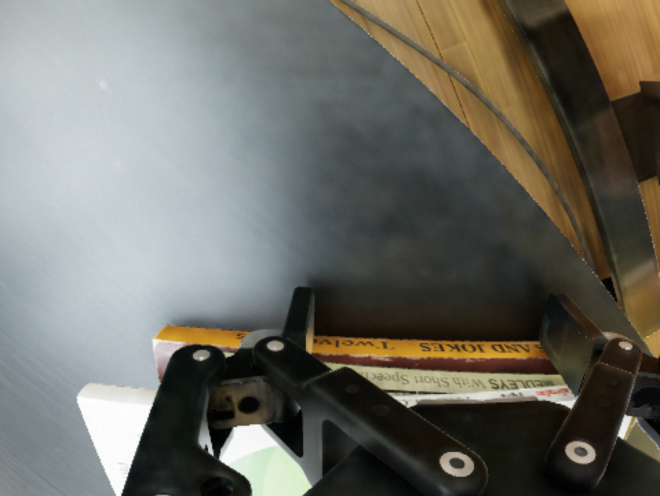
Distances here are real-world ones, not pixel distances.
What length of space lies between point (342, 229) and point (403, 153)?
0.033 meters

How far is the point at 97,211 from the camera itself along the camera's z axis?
0.504ft

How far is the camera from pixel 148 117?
14.2 cm

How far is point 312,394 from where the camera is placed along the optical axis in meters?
0.091

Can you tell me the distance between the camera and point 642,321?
577mm

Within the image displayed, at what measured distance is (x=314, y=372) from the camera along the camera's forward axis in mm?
102

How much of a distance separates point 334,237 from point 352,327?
0.036 metres

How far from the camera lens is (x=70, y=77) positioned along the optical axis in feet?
0.448

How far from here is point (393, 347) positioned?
15.7cm

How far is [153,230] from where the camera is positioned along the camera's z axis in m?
0.155

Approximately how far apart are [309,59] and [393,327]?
0.099 m

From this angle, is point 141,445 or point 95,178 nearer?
point 141,445

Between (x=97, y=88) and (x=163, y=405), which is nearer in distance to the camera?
(x=163, y=405)

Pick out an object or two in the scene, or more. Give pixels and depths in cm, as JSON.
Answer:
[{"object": "book", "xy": [493, 361], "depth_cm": 15.1}]

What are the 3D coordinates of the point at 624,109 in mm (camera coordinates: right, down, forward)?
(380, -181, 478)

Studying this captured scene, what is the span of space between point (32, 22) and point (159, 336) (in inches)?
5.11

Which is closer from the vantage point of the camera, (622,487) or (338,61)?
(622,487)

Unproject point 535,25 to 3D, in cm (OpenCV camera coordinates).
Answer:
(24.2, -26.5, 45.1)
